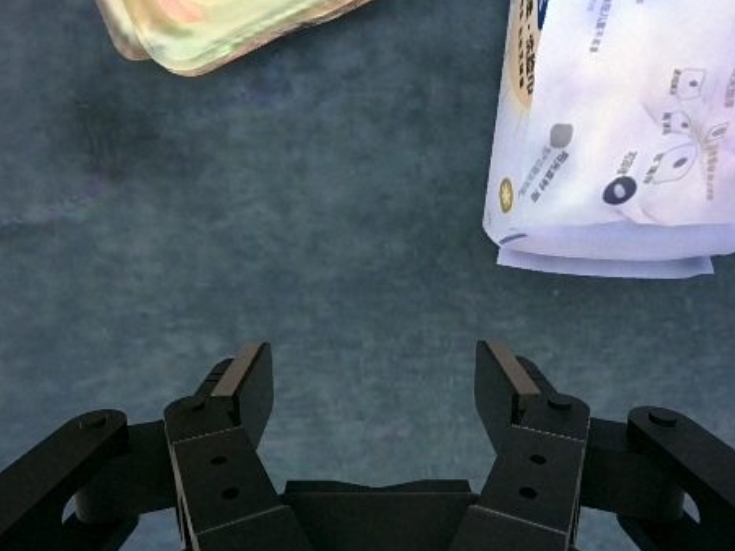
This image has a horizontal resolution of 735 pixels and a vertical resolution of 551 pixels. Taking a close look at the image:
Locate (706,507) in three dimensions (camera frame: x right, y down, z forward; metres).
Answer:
(0.055, 0.038, 0.083)

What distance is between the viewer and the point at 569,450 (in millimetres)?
84

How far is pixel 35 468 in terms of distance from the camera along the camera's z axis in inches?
3.46

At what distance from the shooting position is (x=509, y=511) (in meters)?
0.070

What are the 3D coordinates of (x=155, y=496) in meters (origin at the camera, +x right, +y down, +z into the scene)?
(-0.044, 0.045, 0.104)

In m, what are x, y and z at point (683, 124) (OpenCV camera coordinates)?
(0.115, -0.055, 0.186)

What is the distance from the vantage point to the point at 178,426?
101 mm

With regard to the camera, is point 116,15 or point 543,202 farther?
point 116,15

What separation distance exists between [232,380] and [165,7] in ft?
0.649

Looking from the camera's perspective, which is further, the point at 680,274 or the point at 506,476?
the point at 680,274

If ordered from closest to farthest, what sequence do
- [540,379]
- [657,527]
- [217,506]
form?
[217,506], [657,527], [540,379]

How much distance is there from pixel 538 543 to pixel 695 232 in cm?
18.3

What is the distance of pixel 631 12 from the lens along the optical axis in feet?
0.596

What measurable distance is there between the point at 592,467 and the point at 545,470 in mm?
32

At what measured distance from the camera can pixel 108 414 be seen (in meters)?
0.106

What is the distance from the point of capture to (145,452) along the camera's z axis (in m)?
0.102

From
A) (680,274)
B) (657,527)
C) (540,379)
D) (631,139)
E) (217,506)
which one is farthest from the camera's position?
(680,274)

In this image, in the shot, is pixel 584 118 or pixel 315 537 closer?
pixel 315 537

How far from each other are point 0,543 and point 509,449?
0.077 metres

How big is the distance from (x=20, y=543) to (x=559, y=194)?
190 millimetres

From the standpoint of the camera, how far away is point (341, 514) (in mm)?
78

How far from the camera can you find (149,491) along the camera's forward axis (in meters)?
0.104

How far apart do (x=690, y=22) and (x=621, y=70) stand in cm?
2.7
